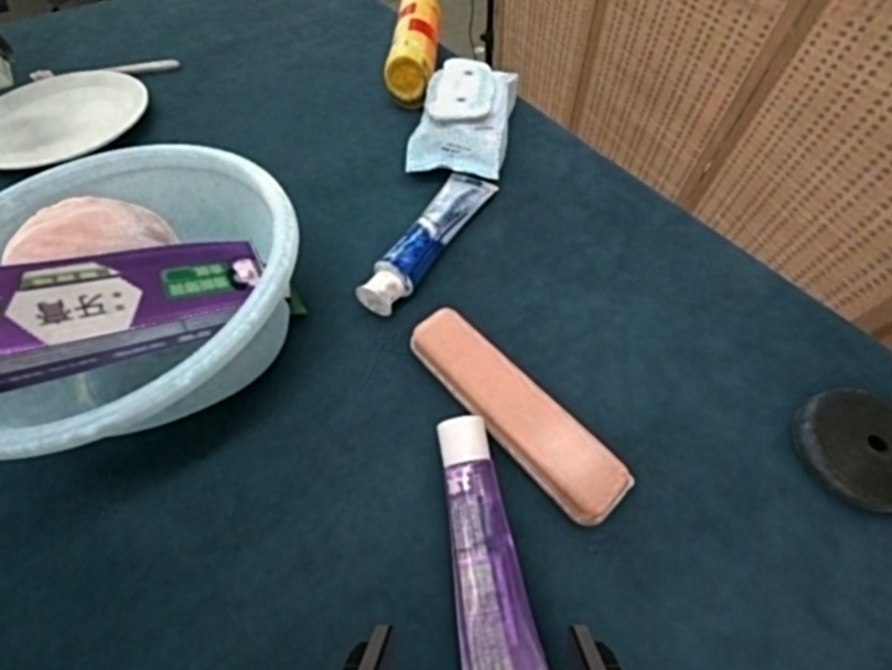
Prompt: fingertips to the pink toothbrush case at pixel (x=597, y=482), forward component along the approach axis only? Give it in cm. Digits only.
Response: 9.1

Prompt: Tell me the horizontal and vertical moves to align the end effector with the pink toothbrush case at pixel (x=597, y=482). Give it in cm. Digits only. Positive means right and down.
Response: [7.7, -3.6]

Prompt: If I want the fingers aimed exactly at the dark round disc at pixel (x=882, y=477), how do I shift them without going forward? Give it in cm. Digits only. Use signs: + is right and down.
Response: [27.1, -3.7]

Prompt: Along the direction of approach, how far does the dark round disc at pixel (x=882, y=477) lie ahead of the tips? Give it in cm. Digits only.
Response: 9.7

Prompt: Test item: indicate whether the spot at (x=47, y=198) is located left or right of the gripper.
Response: left

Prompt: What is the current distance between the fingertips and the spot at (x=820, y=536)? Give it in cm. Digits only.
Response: 25.0

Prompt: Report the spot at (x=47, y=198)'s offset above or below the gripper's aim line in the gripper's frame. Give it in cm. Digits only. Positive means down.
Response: -24.7

